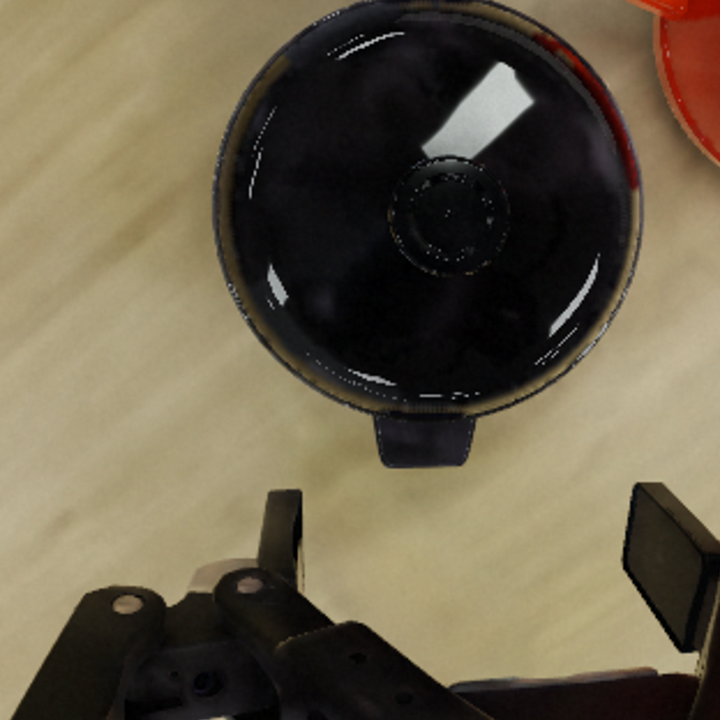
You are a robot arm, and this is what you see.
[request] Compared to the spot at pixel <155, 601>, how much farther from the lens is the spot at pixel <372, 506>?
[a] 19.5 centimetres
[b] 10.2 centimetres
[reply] [a]
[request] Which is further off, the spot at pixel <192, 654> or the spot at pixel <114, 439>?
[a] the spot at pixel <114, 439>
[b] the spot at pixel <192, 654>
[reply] [a]
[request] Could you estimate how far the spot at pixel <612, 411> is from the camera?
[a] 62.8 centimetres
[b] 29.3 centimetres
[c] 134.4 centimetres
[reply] [b]
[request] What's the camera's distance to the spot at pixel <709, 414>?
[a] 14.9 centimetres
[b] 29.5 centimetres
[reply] [b]
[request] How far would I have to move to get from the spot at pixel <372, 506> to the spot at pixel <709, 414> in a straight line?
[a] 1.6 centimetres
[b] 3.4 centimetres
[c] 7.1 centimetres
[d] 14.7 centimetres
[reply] [d]
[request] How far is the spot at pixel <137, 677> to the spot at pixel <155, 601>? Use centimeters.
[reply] 1.2 centimetres.
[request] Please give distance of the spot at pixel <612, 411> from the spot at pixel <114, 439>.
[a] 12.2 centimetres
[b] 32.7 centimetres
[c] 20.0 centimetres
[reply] [c]
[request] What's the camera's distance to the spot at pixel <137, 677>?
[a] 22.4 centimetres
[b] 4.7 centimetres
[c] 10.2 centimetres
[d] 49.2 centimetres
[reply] [c]
